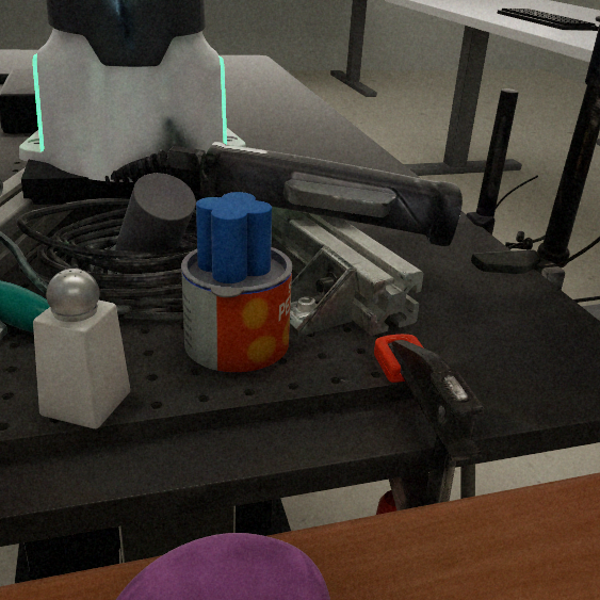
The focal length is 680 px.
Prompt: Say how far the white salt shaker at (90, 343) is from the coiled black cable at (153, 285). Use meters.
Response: 0.116 m.

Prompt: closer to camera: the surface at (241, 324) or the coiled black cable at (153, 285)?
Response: The surface at (241, 324).

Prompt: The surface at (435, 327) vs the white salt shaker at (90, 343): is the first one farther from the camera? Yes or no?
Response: Yes.

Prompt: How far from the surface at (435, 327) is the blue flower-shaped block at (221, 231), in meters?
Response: 0.181 m.

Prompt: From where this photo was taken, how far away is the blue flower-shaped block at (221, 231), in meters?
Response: 0.370 m.

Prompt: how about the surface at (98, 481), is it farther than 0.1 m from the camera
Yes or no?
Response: Yes.

